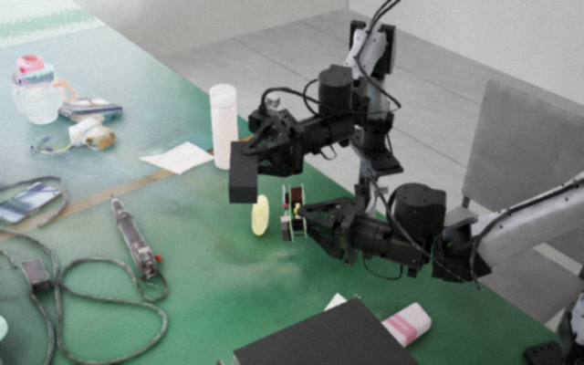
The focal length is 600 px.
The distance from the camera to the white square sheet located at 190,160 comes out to 156 cm.
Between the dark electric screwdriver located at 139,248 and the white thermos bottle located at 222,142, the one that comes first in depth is the dark electric screwdriver.
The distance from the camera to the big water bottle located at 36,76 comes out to 161 cm.
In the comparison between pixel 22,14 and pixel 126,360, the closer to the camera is pixel 126,360.
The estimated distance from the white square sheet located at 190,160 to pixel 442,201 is 87 cm.
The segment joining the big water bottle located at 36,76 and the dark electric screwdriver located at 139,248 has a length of 68 cm.
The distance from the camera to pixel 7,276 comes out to 121 cm.
